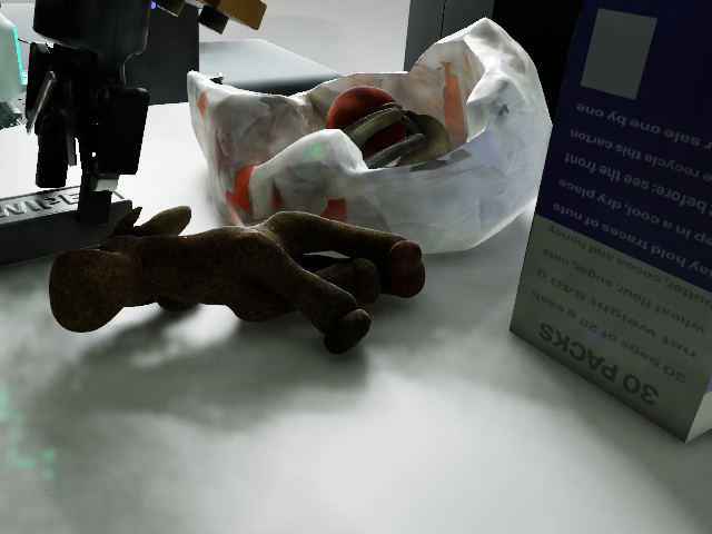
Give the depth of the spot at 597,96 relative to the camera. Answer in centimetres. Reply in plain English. Seen from the camera, the spot at 597,96 lies at a depth of 46.3 cm.
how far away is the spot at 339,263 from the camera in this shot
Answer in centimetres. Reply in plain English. The spot at 339,263 lies at roughly 59.0 cm from the camera.
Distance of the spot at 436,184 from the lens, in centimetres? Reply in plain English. The estimated depth of the spot at 436,184 from the camera is 61.6 cm.
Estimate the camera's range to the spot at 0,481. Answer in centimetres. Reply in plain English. The spot at 0,481 appears at a camera distance of 40.4 cm.
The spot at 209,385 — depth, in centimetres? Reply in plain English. The estimated depth of the spot at 209,385 from the camera is 48.6 cm.
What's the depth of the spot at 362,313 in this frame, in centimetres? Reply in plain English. Along the camera's viewing axis, the spot at 362,313 is 51.9 cm out.
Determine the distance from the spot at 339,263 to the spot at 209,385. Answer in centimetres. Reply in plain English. The real-world distance between the spot at 339,263 and the spot at 209,385 is approximately 14.4 cm.
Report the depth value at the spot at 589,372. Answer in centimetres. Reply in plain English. The range from the camera to the spot at 589,372 is 51.6 cm.
